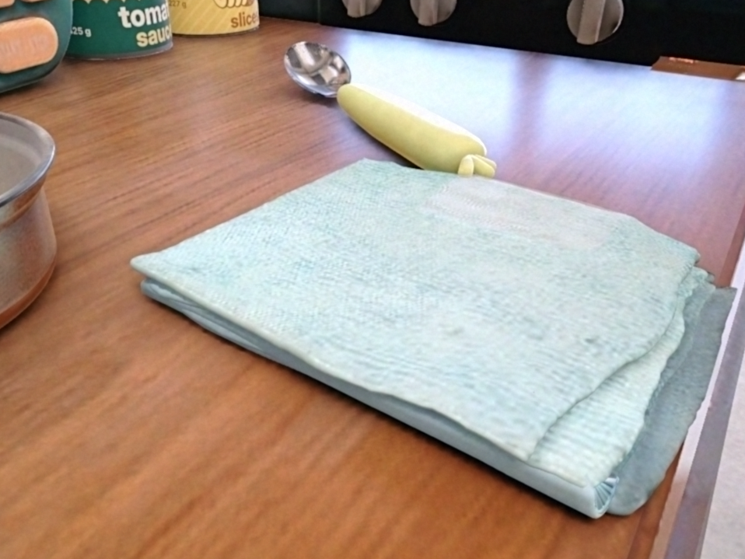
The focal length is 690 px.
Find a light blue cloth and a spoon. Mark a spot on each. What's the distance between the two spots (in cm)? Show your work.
Light blue cloth: at (419, 333), depth ≈ 14.1 cm
Spoon: at (411, 126), depth ≈ 23.3 cm
Difference across the image ≈ 6.7 cm
Depth difference = 23.3 - 14.1 = 9.2 cm
Distance = √(difference across the image² + depth difference²) = √(6.7² + 9.2²) = 11.4 cm
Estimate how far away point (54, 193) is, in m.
0.221
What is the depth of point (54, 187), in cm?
22.5
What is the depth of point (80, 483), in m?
0.117
